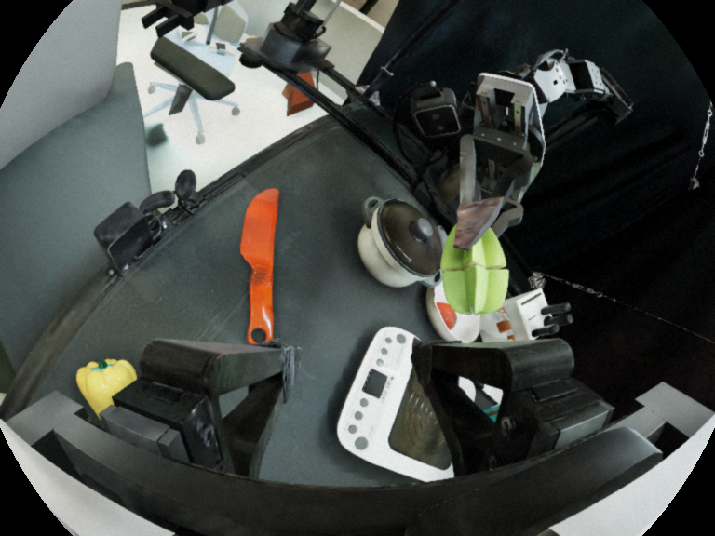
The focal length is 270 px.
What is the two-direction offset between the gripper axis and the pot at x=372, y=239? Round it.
right: 0.02 metres / up: 0.04 metres
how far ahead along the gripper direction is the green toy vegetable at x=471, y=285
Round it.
roughly 0.05 metres
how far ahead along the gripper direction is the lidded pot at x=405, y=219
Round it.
roughly 0.22 metres
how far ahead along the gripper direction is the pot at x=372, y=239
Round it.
roughly 0.21 metres
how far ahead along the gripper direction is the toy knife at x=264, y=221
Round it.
roughly 0.18 metres
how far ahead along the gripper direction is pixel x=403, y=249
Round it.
roughly 0.19 metres
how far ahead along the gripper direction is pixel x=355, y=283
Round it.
roughly 0.21 metres
